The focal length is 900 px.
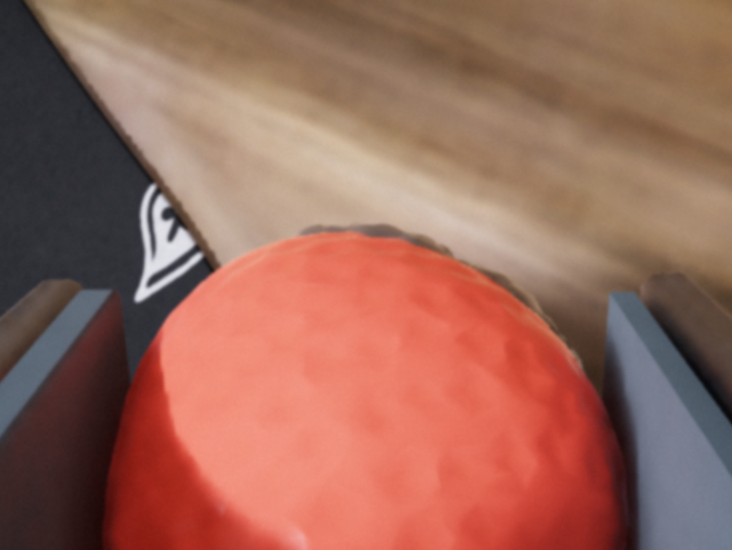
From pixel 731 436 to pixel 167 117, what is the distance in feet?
0.359

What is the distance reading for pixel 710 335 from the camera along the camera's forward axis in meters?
0.061

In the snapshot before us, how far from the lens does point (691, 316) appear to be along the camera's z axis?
65 mm

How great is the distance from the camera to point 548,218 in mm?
118

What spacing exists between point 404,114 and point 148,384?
72 millimetres

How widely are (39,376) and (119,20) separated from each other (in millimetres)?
103

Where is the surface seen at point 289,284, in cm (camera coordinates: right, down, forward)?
(-0.6, 0.1, 6.5)

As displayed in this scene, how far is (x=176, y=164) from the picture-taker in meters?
0.140

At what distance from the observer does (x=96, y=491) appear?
68 millimetres

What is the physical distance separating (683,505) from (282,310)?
0.029 metres

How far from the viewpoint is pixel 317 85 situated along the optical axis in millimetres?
133

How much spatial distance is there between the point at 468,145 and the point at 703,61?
3.2cm

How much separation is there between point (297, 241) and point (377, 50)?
66 millimetres

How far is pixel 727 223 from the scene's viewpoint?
0.362ft

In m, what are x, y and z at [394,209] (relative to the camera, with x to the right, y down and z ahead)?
(0.004, -0.009, 0.126)

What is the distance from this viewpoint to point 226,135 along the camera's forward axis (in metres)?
0.137

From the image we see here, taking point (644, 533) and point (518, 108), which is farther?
point (518, 108)

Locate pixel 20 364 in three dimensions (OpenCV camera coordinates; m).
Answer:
(-0.023, 0.006, 0.060)

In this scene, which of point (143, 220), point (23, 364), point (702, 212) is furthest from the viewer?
point (143, 220)

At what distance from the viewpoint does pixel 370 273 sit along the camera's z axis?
0.065 m

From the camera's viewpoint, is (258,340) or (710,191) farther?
(710,191)

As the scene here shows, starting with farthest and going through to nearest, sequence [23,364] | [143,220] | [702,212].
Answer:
1. [143,220]
2. [702,212]
3. [23,364]
